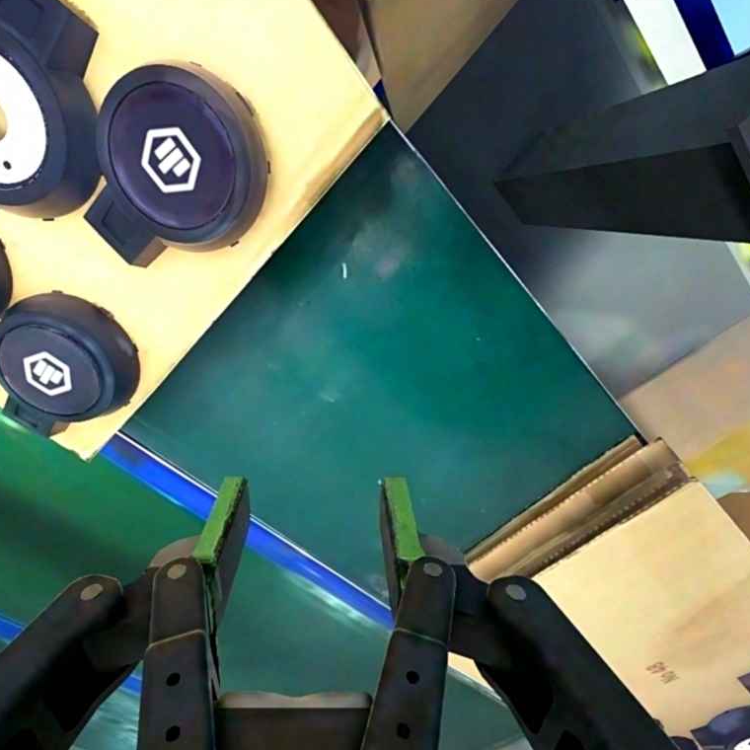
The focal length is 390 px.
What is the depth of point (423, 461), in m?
0.463
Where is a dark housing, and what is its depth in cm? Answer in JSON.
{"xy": [50, 47], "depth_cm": 19.1}
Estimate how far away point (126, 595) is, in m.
0.099
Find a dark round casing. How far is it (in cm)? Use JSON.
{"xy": [37, 361], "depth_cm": 25.6}
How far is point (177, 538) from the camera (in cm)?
52.1
